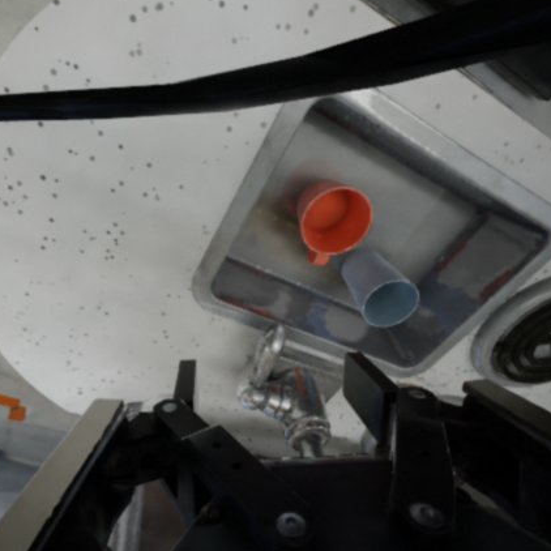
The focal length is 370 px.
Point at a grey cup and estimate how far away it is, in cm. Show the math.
Pixel: (383, 304)
Opposite edges: (343, 263), (407, 317)
Apparent size = √((407 − 343)² + (317 − 263)²) = 84 px
Physical size ≈ 7.6 cm
Depth = focal length × physical size ÷ apparent size = 370 × 7.6 ÷ 84 = 33.5 cm
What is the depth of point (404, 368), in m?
0.35
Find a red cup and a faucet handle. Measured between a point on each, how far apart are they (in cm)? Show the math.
Red cup: at (328, 205), depth ≈ 32.0 cm
Faucet handle: at (256, 394), depth ≈ 28.9 cm
Gap across the image ≈ 17.1 cm
Depth gap = 32.0 − 28.9 = 3.1 cm
Total distance = √(gap across the image² + depth gap²) = √(17.1² + 3.1²) = 17.4 cm
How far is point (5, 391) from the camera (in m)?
1.13
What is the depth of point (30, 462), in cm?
135.9
